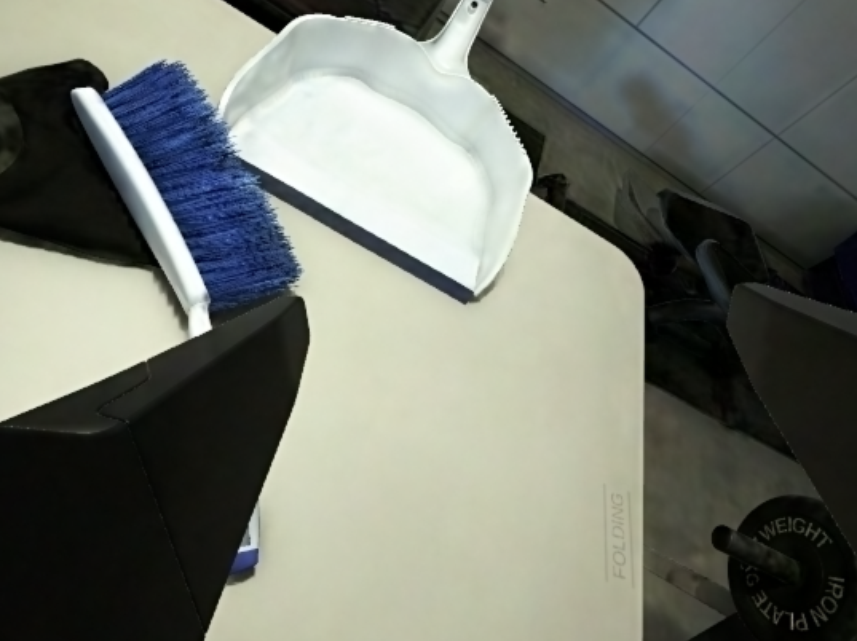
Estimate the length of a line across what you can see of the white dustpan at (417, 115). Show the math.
Real span ~ 24.7 cm
Edge pixels: (277, 35), (531, 180)
Span in the image = sqrt((531 - 277)**2 + (180 - 35)**2) = 292 px
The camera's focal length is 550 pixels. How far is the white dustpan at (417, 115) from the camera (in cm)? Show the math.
Distance = focal length * real span / span in the image = 550 * 24.7 / 292 = 46.5 cm
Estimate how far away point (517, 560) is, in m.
0.369
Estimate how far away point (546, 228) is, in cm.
56.2
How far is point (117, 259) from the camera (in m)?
0.327
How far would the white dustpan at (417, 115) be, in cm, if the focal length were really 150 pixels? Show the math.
Distance = focal length * real span / span in the image = 150 * 24.7 / 292 = 12.7 cm
